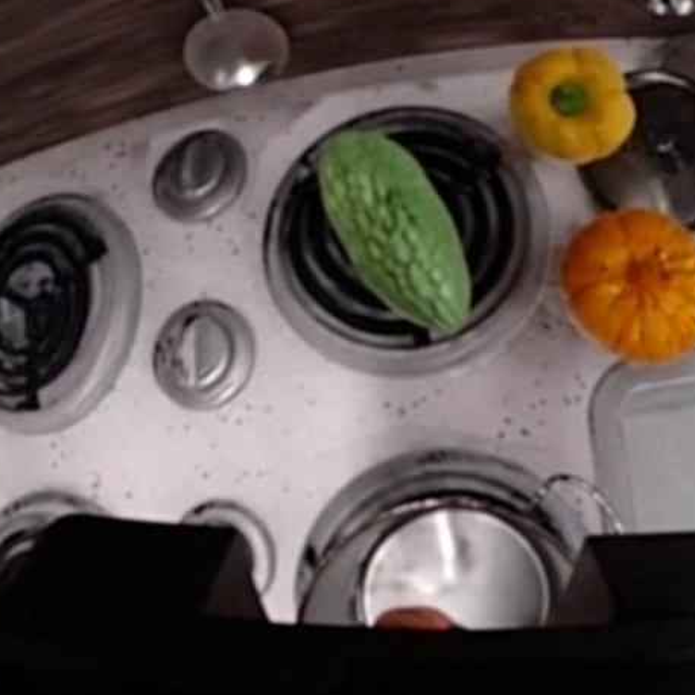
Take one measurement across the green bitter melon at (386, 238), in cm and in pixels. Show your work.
True span ≈ 4.0 cm
Edge pixels: (351, 258), (445, 207)
Span in the image = √((445 - 351)² + (258 - 207)²) = 107 px
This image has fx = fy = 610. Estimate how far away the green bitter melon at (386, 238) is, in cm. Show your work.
Depth = focal length · true span / span in the image = 610 · 4.0 / 107 = 22.8 cm
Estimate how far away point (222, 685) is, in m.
0.036
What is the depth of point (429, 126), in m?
0.272
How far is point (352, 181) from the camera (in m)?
0.215
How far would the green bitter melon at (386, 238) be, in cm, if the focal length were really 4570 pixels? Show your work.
Depth = focal length · true span / span in the image = 4570 · 4.0 / 107 = 170.8 cm
